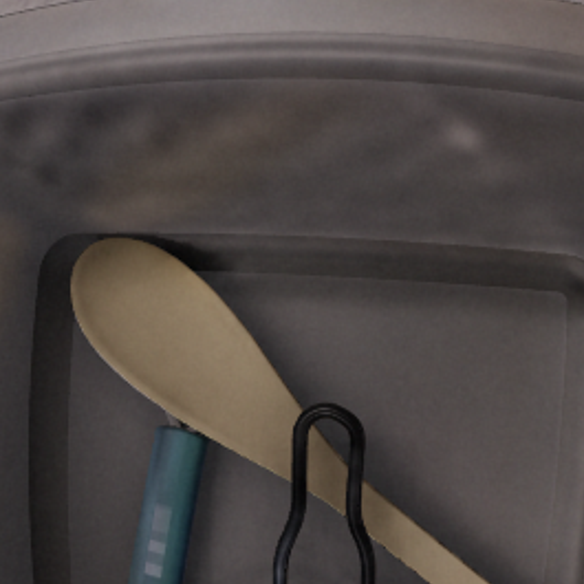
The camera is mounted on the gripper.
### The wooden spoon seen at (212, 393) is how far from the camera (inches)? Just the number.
5.2

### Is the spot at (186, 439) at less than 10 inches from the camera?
yes

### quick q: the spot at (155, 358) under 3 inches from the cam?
no

